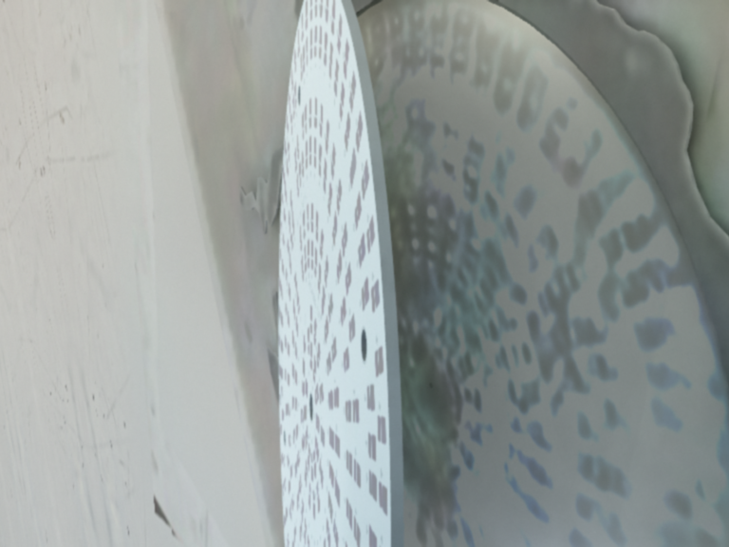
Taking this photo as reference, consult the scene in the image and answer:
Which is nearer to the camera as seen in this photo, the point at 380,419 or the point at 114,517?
the point at 380,419

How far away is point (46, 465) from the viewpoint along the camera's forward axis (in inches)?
24.66

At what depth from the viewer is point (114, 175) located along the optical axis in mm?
348

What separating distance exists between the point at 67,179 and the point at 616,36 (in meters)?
0.35

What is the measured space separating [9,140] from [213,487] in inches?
13.04

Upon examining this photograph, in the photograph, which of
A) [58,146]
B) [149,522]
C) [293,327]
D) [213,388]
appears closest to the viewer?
[293,327]

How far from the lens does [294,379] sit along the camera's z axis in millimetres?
178

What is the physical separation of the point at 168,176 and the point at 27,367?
0.39 m

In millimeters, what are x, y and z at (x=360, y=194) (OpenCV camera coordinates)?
(0, -8, 103)

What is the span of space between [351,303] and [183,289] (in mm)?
191

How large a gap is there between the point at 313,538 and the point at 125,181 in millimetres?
212

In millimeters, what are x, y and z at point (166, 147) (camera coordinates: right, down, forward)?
(-58, -37, 287)

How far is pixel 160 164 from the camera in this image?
0.29 meters

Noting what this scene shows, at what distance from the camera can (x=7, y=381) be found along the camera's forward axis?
752 mm

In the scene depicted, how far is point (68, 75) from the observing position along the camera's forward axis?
15.34 inches

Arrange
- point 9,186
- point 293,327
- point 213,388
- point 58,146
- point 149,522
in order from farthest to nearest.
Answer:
point 9,186
point 58,146
point 149,522
point 213,388
point 293,327

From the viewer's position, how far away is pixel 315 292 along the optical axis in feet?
0.47

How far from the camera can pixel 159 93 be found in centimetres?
28.4

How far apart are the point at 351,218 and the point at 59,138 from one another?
34.8cm

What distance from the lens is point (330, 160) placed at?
126mm

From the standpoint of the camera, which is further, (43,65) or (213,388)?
(43,65)

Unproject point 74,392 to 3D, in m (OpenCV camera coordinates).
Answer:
(-0.146, 0.060, 0.490)
